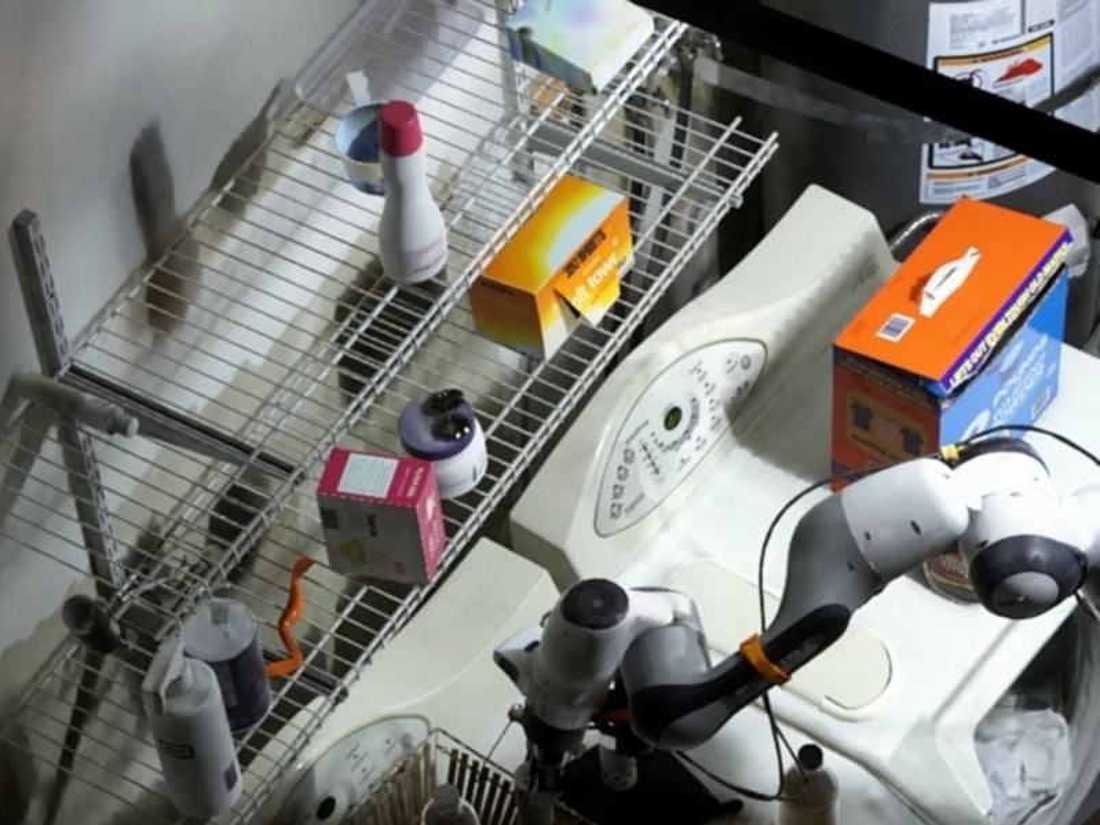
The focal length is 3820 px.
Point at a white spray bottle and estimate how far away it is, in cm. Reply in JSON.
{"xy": [198, 765], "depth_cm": 407.7}
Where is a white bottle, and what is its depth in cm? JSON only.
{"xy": [402, 154], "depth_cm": 393.7}
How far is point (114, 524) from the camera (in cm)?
434.8
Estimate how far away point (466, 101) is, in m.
4.663
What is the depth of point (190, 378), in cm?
435.7
